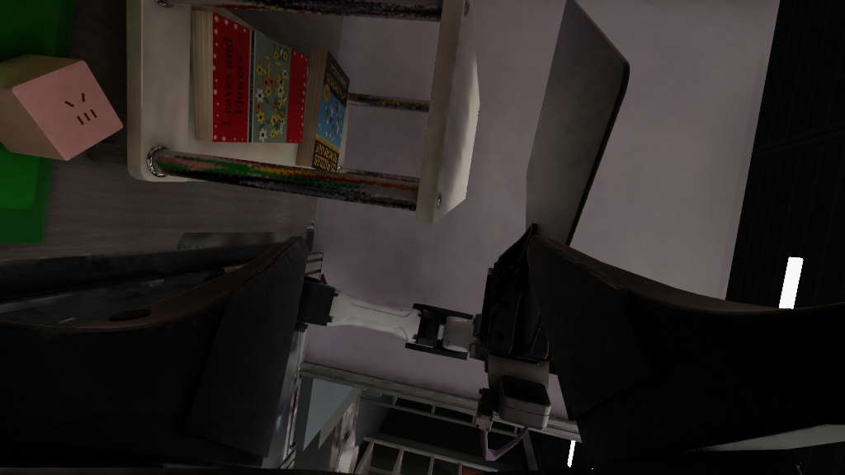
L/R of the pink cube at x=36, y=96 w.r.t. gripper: Left
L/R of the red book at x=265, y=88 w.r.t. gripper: Left
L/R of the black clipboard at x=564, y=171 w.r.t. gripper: Right
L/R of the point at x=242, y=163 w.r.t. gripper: Left
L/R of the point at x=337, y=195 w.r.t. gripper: Left
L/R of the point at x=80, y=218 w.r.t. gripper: Left
